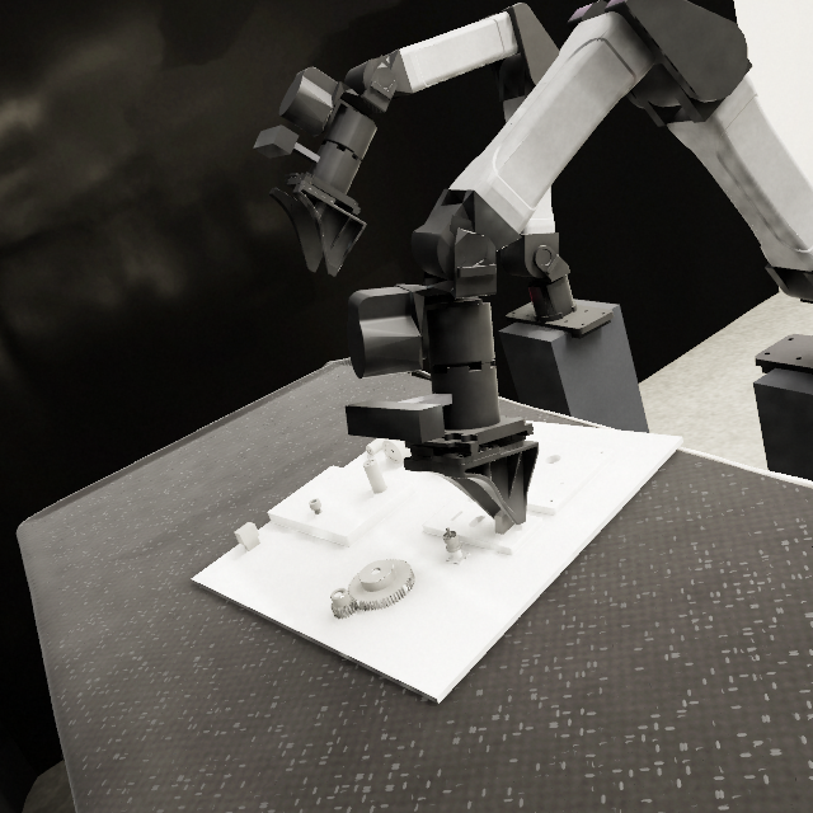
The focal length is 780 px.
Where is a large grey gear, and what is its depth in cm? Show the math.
Pixel: (384, 582)
Opposite edges: (353, 598), (411, 569)
Size in the image = sqrt((411 - 353)^2 + (598 - 569)^2) = 65 px
True size ≈ 5.8 cm
Depth = focal length * true size / size in the image = 780 * 5.8 / 65 = 69.6 cm
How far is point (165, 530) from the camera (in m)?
1.010
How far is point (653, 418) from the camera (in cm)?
251.7
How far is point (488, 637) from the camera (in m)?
0.617
